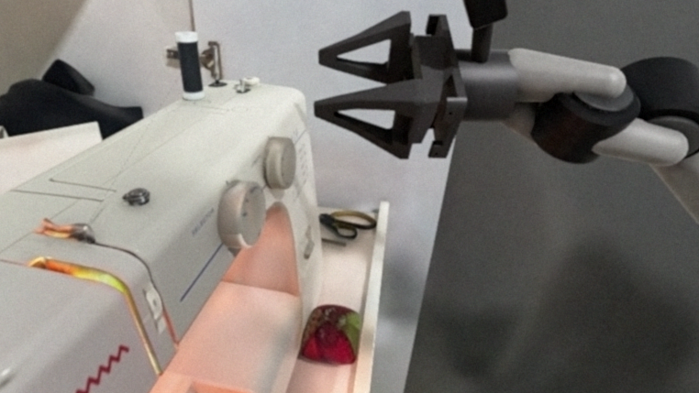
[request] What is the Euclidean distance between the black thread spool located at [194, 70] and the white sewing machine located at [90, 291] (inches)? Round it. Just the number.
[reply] 9
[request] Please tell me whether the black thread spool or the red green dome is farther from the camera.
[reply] red green dome
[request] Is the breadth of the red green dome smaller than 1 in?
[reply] no
